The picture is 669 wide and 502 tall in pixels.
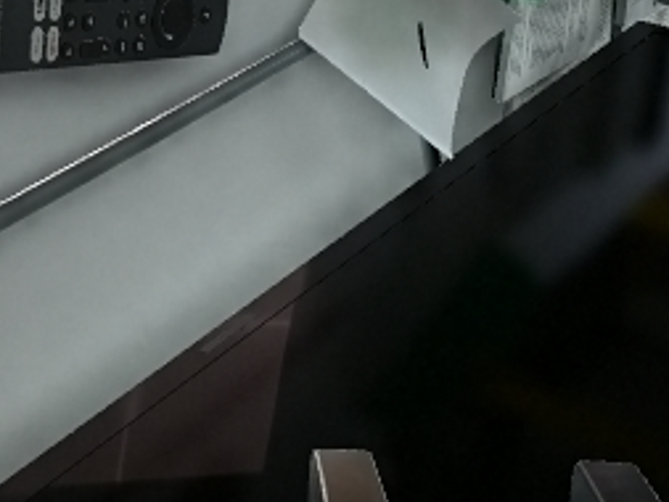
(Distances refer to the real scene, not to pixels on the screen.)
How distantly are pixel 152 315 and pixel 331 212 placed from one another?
16.0cm

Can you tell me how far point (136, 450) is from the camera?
58.8 centimetres

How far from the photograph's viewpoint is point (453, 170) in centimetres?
80.9

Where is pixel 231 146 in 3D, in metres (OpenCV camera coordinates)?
(-0.053, -0.053, 0.707)

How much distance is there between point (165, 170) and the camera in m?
0.67

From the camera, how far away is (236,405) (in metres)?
0.62

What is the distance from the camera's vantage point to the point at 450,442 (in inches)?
23.56

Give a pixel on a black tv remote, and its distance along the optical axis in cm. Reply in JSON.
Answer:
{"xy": [27, 30], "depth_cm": 53.9}

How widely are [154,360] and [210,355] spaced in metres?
0.06

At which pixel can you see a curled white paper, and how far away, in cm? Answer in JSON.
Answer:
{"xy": [353, 3], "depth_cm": 74.4}

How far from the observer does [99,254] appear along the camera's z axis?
641 millimetres

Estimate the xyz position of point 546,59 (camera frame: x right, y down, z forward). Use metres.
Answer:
(0.140, -0.127, 0.941)

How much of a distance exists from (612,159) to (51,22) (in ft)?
1.28

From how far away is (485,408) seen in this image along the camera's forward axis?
0.62m

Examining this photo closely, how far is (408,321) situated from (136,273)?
0.14 m

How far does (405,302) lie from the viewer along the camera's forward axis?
0.69 metres
